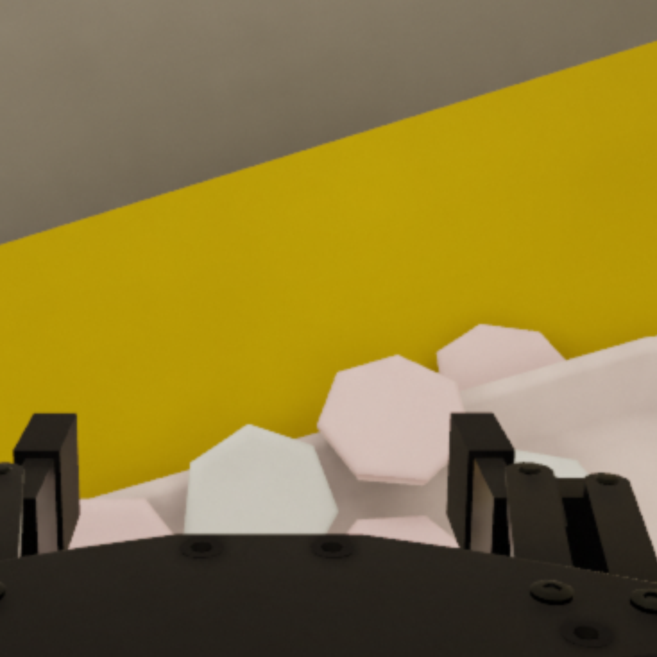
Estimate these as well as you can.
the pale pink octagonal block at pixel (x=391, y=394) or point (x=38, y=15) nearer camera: The pale pink octagonal block at pixel (x=391, y=394).
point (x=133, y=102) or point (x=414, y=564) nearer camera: Point (x=414, y=564).
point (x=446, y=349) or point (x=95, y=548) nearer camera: Point (x=95, y=548).
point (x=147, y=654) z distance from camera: 11.4 cm.
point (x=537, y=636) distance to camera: 11.9 cm.
